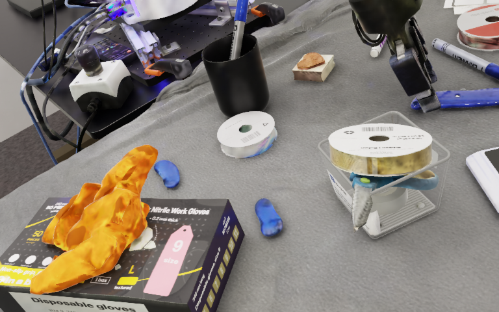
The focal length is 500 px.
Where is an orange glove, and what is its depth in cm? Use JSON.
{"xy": [115, 221], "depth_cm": 49.1}
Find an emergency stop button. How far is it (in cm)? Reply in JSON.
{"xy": [89, 88], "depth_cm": 85.2}
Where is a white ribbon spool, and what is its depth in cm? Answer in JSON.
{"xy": [243, 140], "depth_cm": 67.4}
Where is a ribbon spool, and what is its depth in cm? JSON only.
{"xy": [356, 157], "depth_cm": 46.2}
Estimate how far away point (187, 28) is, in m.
1.04
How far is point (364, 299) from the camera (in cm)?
46.3
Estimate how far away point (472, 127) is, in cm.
61.1
